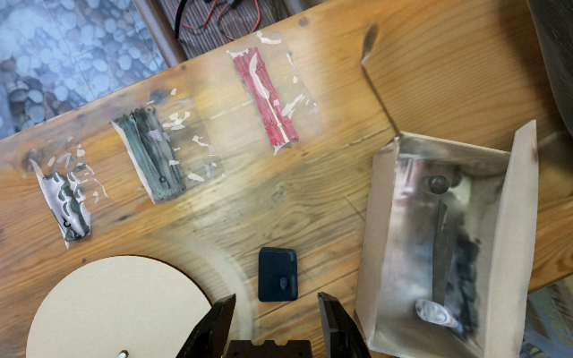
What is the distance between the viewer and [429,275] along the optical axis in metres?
0.210

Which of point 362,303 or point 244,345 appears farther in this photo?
point 362,303

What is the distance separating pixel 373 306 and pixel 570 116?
0.311 m

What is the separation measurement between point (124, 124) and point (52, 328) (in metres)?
0.234

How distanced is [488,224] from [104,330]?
0.415m

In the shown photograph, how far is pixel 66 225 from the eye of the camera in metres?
0.200

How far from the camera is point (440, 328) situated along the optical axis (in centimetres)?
19.7

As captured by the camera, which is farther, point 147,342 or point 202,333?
point 147,342

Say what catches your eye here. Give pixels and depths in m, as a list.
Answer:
- black rounded rectangular block (279, 270): 0.200 m

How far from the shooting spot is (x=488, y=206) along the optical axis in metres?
0.176

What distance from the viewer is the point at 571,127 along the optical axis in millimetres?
204

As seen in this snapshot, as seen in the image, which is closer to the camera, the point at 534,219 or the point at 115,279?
the point at 534,219

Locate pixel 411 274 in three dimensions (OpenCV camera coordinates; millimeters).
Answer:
(150, 115, 210)

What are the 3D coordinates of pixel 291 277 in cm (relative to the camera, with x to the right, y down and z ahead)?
(0.6, 11.4, 20.0)

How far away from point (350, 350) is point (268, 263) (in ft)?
0.393

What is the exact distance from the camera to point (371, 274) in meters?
0.181

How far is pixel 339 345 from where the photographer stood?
0.099 metres

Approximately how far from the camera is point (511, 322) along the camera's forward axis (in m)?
0.145
